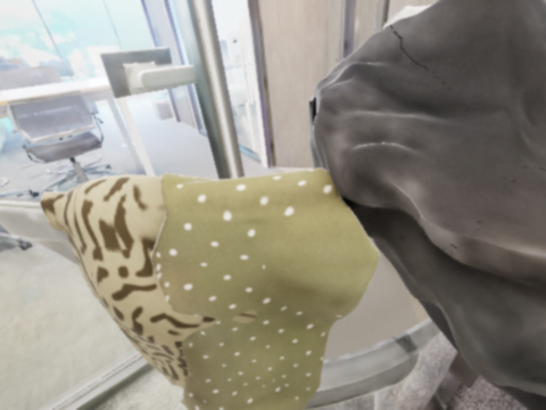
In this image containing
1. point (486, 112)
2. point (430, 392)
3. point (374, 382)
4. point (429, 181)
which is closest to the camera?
point (429, 181)

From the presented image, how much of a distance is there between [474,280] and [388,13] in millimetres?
1494

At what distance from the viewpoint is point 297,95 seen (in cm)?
239.7

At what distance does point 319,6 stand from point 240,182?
2.447 metres

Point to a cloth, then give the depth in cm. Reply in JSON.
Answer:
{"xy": [114, 240], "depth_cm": 12.6}

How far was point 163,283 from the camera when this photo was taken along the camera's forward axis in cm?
12.7

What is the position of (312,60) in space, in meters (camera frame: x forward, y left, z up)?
(2.209, -0.349, 1.247)

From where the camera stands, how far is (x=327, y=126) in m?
0.130

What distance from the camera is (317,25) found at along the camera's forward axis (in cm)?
206.0

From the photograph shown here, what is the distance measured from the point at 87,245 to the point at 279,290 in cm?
9.9

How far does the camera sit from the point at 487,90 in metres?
0.138

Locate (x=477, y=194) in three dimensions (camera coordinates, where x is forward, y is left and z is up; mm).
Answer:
(111, -92, 5)

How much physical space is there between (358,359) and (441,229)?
0.267m

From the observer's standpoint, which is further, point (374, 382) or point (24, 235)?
point (374, 382)

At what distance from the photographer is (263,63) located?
2.374 metres

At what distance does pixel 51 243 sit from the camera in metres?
0.220

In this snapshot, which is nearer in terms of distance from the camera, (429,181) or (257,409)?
(429,181)

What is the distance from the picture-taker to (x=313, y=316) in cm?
14.9
